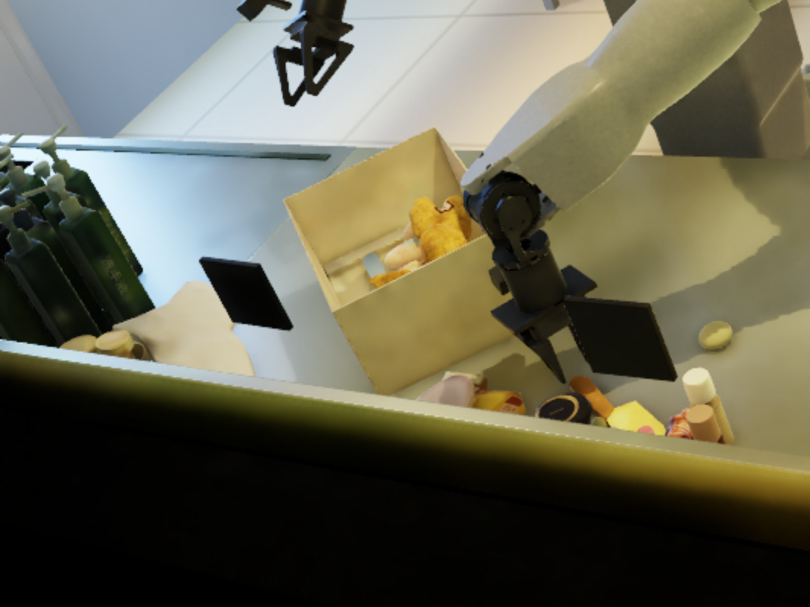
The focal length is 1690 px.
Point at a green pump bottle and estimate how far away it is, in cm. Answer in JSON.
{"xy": [98, 244], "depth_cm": 220.5}
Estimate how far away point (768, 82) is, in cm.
225.2
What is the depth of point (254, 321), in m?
1.78
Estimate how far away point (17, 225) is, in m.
2.22
